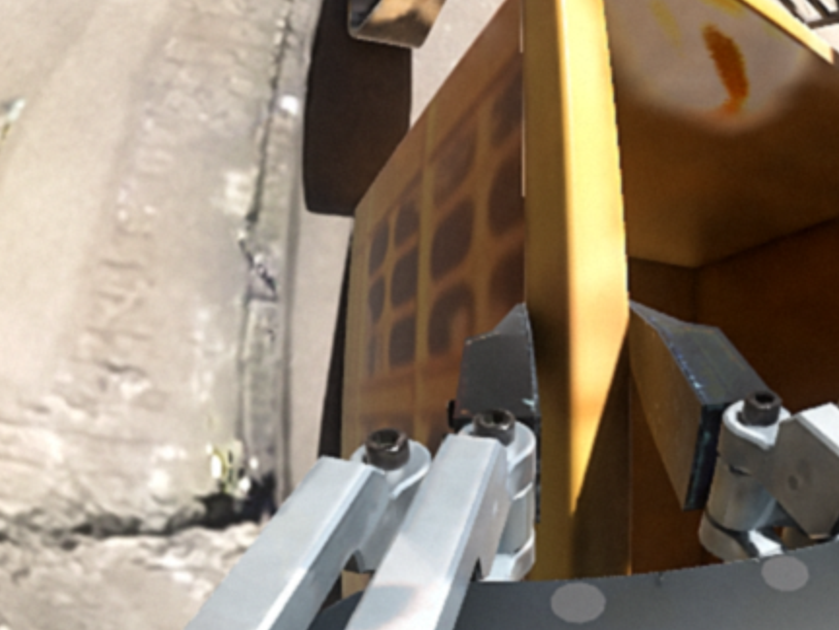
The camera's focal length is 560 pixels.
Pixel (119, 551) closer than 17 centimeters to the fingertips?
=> no
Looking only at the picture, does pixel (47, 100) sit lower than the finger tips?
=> No.
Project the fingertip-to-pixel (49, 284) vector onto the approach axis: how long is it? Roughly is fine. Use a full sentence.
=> In the pointing direction, the distance still to close between the jaws and pixel (49, 284) is 13 centimeters.
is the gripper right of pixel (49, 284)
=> yes
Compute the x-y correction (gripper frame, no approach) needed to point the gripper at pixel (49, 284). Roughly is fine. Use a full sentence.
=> Aligning the claw with pixel (49, 284) in the gripper's frame takes 30 centimeters to the left and 5 centimeters down.
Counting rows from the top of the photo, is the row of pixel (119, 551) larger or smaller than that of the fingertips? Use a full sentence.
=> The row number is larger for pixel (119, 551).
